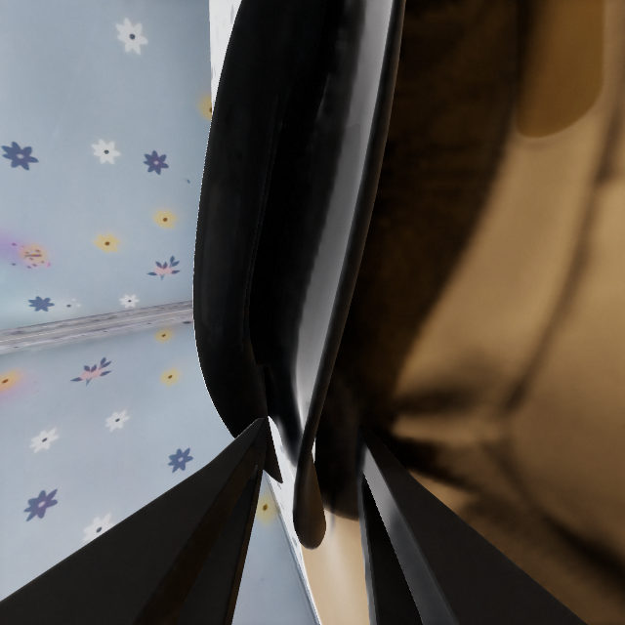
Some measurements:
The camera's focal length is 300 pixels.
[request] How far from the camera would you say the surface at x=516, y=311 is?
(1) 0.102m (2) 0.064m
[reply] 2
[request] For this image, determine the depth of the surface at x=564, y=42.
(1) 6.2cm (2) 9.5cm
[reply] 1
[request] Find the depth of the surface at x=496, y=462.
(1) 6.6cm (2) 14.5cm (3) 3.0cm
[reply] 1
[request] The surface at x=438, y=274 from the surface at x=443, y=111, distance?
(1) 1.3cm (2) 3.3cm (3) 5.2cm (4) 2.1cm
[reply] 3
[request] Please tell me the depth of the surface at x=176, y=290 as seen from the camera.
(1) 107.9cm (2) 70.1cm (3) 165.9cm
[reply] 2
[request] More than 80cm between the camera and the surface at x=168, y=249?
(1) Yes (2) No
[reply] 2
